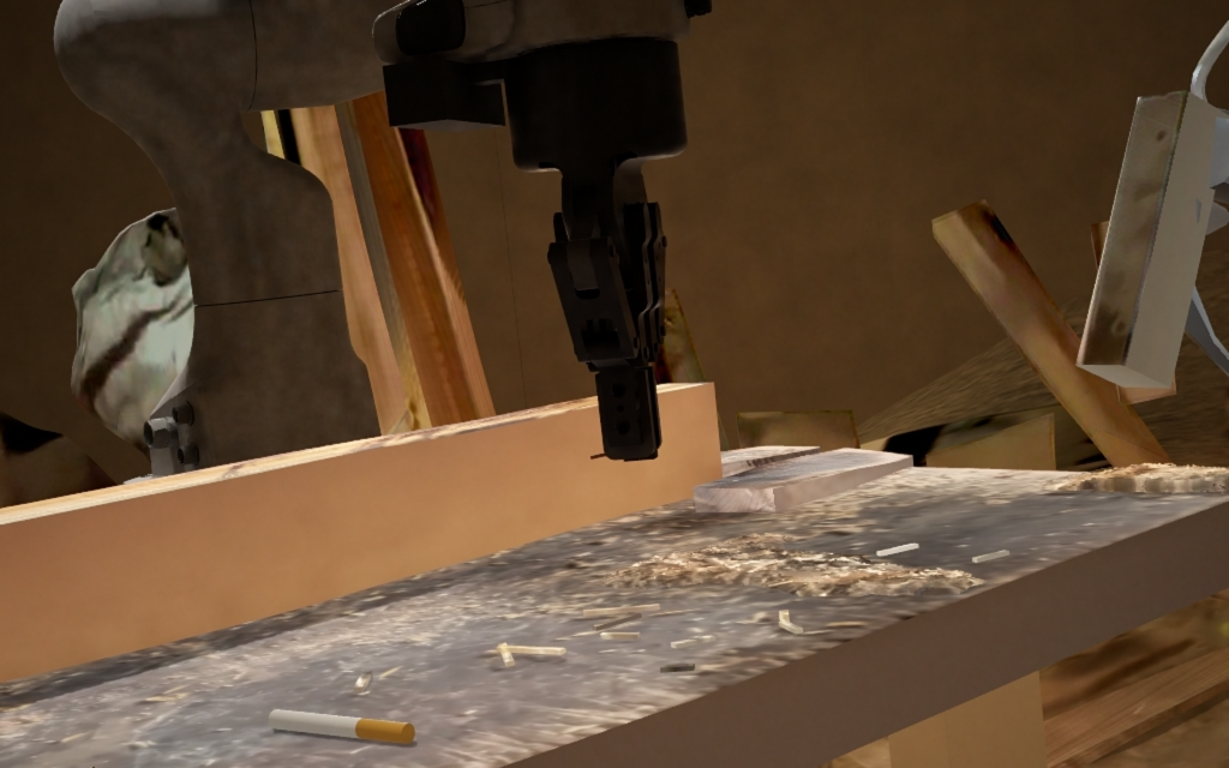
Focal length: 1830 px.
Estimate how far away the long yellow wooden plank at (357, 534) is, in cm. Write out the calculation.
Physical span ≈ 8.3 cm
Opposite edges: (337, 444), (369, 587)
Span in the image = sqrt((369 - 337)^2 + (587 - 444)^2) = 147 px
Depth = focal length * physical span / span in the image = 1830 * 8.3 / 147 = 103.3 cm
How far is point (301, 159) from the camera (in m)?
1.762
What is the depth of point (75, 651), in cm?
86.8
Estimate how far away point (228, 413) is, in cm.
130.8
